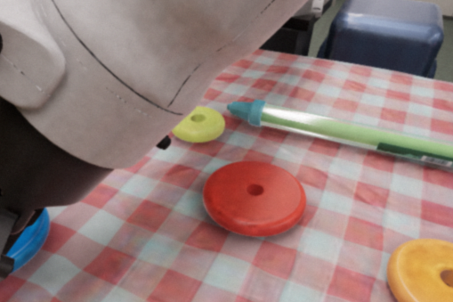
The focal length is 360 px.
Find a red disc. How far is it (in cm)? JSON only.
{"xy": [272, 195], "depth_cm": 33.7}
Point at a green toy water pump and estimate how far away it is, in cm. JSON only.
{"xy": [355, 134], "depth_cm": 40.4}
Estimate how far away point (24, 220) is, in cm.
20.6
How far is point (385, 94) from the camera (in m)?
0.521
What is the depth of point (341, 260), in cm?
30.4
